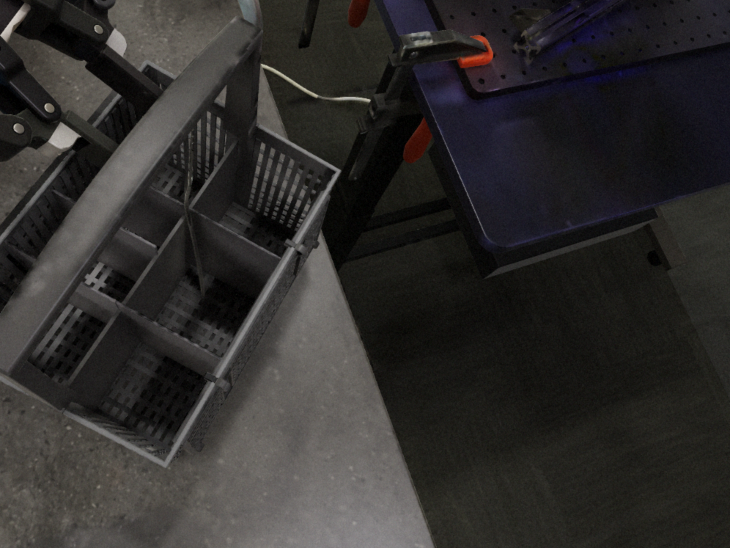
1. Which one is more in the foreground, point [395, 300] or the grey cutlery basket at pixel [97, 223]?
the grey cutlery basket at pixel [97, 223]
2. Tell me the distance from the camera to the fork at pixel [187, 192]. (Unit: inches)
13.3 inches
3. How much distance separates the camera from point [562, 384]? (Unit: inches)
62.7 inches
4. I want to know how far point [112, 303] is from the camera. (Unit: inches)
13.2 inches
5. camera to point [346, 502] distance pls
(Unit: inches)
17.1 inches
6. Report the depth value at point [338, 101]. (Unit: inches)
67.3 inches
7. Now determine: point [105, 370] or point [642, 381], which is farther from the camera?
point [642, 381]
